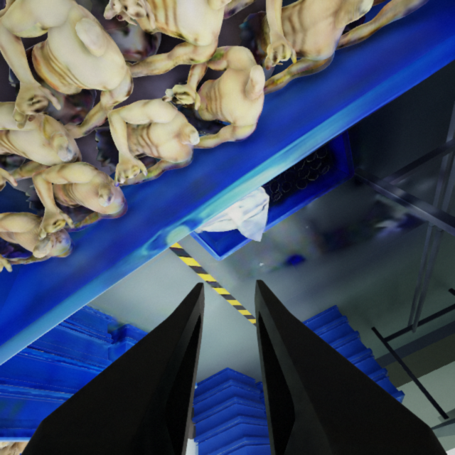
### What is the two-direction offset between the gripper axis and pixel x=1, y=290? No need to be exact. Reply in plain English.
You'd move 31 cm left and 13 cm down.

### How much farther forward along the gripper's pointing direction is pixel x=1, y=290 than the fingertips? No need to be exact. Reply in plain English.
Something like 13 cm.

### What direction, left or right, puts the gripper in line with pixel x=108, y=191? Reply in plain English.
Left!

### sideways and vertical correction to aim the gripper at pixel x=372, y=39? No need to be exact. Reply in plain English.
Shift 14 cm right and 15 cm up.

